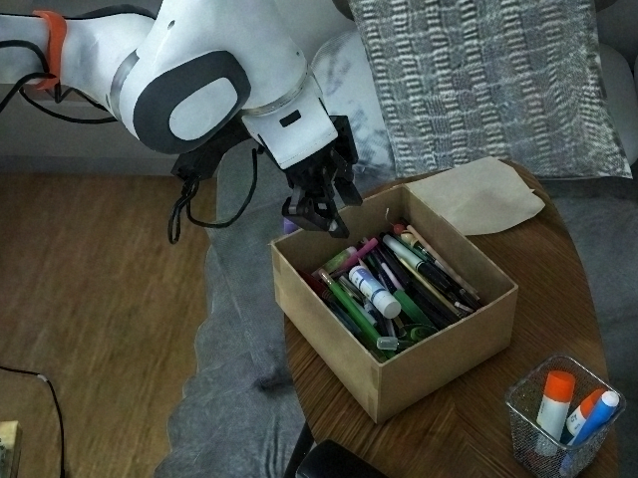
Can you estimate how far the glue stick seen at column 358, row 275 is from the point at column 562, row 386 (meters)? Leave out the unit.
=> 0.30
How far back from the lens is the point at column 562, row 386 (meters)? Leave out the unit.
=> 1.08
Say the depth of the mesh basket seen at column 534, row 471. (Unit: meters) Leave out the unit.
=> 1.12
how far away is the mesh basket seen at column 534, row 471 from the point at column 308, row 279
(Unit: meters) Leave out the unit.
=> 0.36
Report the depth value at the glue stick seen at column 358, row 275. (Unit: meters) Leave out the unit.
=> 1.26
